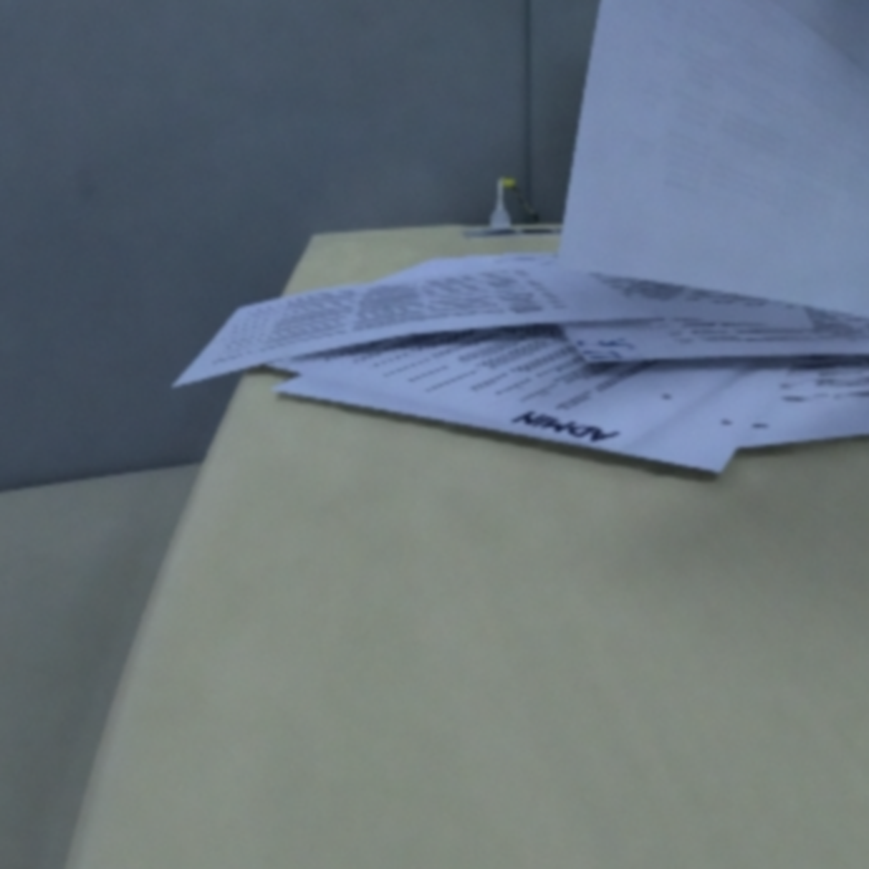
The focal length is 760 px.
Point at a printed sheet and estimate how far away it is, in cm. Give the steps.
Position in the image: (483, 299)
Edges: (209, 342), (608, 285)
Size in the image = √((608 − 209)² + (342 − 285)²) = 403 px
Physical size ≈ 26.5 cm
Distance from the camera = focal length × physical size ÷ size in the image = 760 × 26.5 ÷ 403 = 50.0 cm
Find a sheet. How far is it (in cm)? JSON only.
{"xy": [812, 71], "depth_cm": 23.7}
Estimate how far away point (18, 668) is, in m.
0.617
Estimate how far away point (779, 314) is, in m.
0.429
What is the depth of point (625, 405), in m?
0.302
